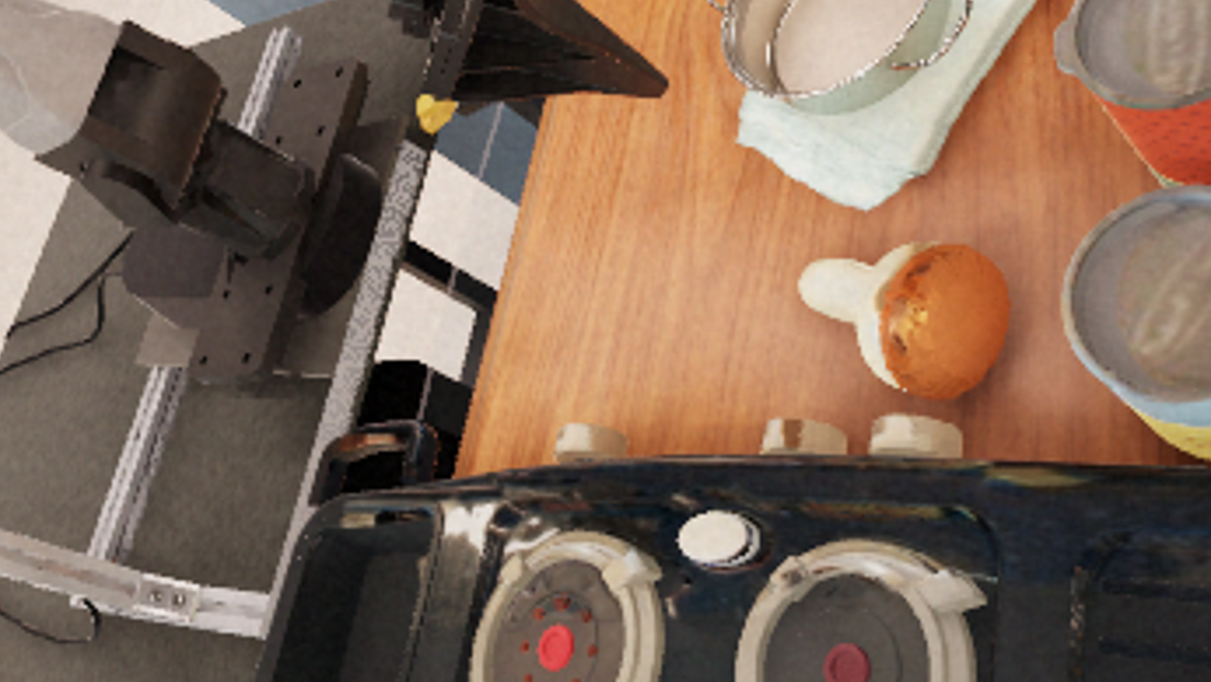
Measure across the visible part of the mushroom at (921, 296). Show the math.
True size: about 5.0 cm
Edge pixels: (864, 354), (970, 248)
Size in the image = sqrt((970 - 864)^2 + (354 - 248)^2) = 150 px
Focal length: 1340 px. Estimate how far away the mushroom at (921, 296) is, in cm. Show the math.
Distance = focal length * true size / size in the image = 1340 * 5.0 / 150 = 44.7 cm
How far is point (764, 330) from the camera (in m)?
0.53
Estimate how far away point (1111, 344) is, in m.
0.39
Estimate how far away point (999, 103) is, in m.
0.51
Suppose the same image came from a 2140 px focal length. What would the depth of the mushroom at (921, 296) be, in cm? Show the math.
Distance = focal length * true size / size in the image = 2140 * 5.0 / 150 = 71.3 cm
